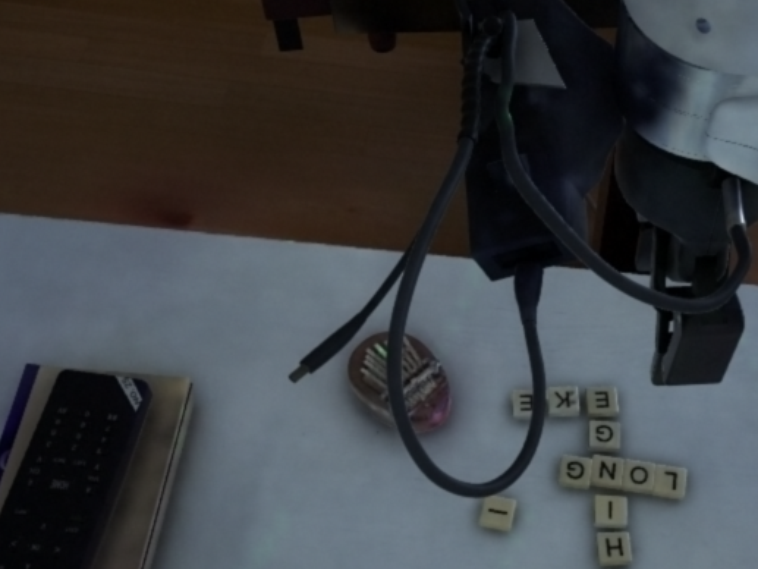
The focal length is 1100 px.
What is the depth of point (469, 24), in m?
0.454
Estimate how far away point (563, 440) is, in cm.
67.9
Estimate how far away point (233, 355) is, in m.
0.716
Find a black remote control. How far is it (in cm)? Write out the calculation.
Pixel: (75, 453)
Endpoints: (9, 490), (108, 526)
Span in the image = sqrt((108 - 9)**2 + (526 - 490)**2) = 105 px
True span ~ 5.9 cm
Distance = focal length * true span / span in the image = 1100 * 5.9 / 105 = 61.8 cm
